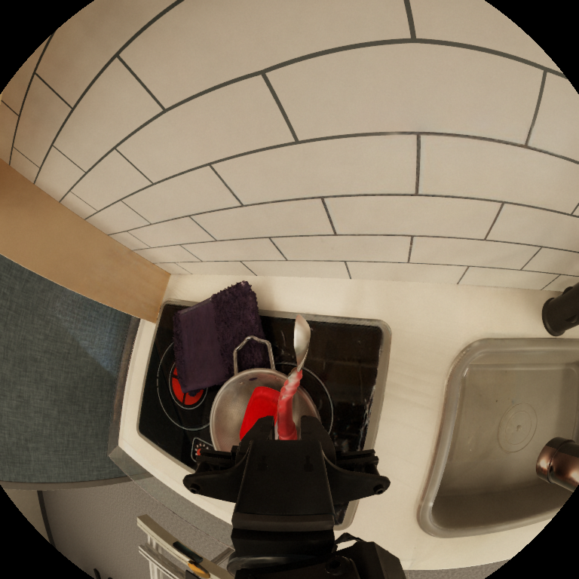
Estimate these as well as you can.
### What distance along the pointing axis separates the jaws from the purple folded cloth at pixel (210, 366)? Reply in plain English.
Moving straight along its axis, the tool tip reaches the level of the purple folded cloth at pixel (210, 366) after 5.9 centimeters.

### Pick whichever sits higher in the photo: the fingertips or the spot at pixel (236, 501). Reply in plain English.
The fingertips are higher in the photo.

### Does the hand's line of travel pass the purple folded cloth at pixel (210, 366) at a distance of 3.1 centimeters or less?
No

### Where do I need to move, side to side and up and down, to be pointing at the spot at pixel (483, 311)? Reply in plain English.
To center the spot at pixel (483, 311) on the tool axis, the gripper moves 16.9 centimeters right and 7.6 centimeters up.

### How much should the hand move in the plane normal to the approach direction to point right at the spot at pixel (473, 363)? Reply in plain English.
In the gripper's own frame, pointing the fingers straight at the spot at pixel (473, 363) calls for a shift of 19.2 centimeters right and 1.8 centimeters up.

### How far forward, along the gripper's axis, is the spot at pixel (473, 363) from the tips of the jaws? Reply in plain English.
In the pointing direction, the distance still to close between the jaws and the spot at pixel (473, 363) is 4.3 centimeters.

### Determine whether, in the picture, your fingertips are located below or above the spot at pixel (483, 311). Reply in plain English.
In the picture, the fingertips are below the spot at pixel (483, 311).

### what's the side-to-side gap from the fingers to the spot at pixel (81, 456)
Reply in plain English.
Lining my fingers up with the spot at pixel (81, 456) takes a sideways move of 35.4 centimeters left.

